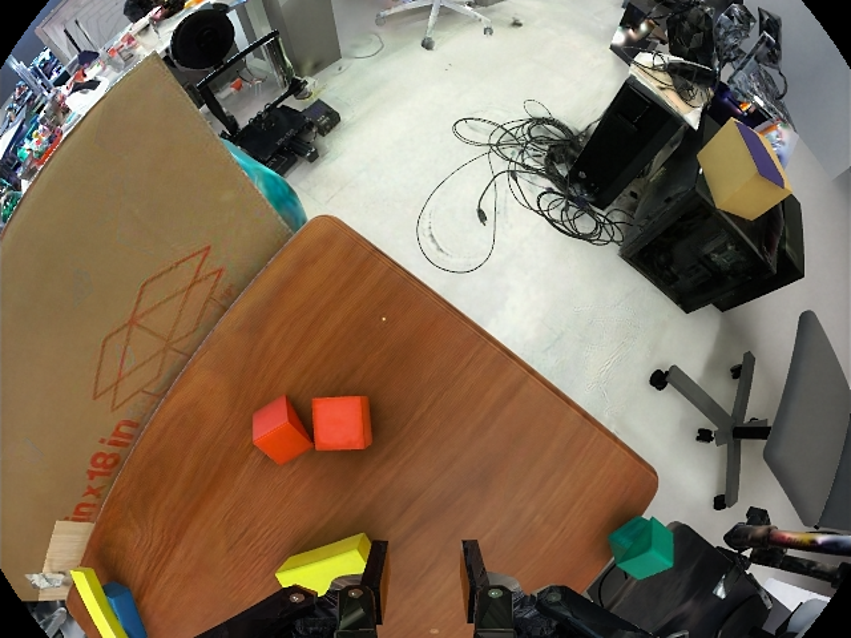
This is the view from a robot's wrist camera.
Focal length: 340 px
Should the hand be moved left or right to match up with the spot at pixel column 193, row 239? Hmm, left.
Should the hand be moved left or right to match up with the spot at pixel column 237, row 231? Hmm, left.
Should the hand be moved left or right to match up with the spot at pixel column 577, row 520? Hmm, right.
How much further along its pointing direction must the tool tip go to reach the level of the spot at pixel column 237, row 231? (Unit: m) Still 0.066 m.
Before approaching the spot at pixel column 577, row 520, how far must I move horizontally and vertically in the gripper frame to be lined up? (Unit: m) Move 0.105 m right and 0.025 m down.
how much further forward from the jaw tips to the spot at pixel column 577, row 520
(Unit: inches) Estimated 2.5 in.
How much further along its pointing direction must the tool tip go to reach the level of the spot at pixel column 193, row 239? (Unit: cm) Estimated 4.2 cm.
